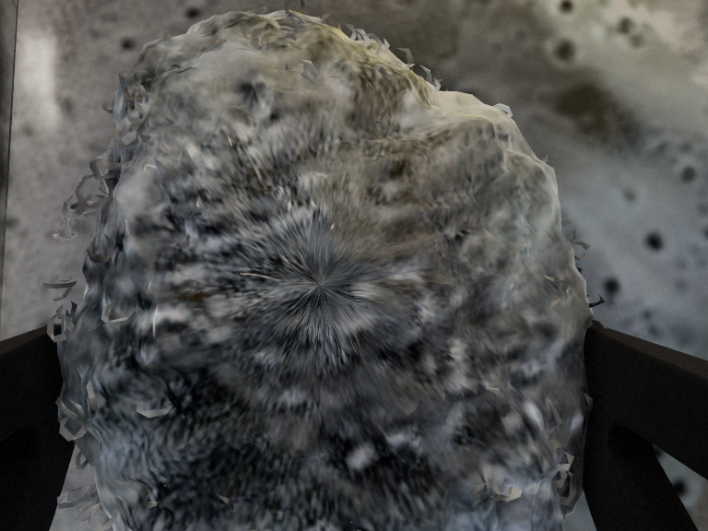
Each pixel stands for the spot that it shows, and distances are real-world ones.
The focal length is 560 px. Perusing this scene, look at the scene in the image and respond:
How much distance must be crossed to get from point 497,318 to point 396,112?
0.030 m

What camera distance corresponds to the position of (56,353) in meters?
0.074

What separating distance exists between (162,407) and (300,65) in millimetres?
47

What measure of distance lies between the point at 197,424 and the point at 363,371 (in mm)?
20

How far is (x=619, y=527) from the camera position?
0.234 feet

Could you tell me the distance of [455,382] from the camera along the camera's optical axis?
6.7cm

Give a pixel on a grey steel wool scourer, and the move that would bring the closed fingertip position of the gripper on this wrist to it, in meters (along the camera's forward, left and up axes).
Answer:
[335,244], offset (-0.019, -0.003, 0.017)

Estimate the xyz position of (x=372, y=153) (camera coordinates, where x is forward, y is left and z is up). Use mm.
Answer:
(72, -2, 14)

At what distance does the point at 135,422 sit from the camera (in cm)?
6.4

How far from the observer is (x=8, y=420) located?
62 millimetres

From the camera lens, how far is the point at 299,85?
74 millimetres

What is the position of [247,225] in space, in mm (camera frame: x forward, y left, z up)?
(68, 13, 5)

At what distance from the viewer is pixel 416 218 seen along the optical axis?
0.069 metres

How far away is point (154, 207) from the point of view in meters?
0.068

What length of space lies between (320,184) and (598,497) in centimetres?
5.4
